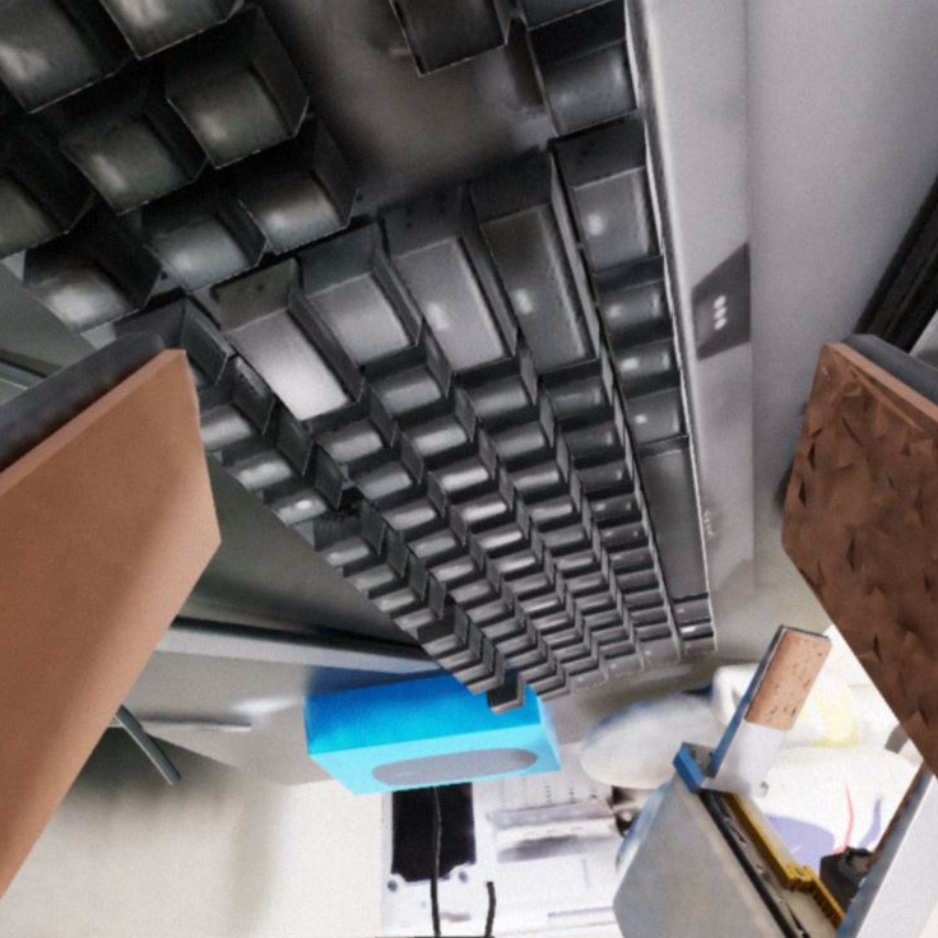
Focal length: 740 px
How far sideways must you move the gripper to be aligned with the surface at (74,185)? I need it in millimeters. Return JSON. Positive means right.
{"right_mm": -75}
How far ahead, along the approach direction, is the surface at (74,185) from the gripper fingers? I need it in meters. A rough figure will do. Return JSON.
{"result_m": 0.06}
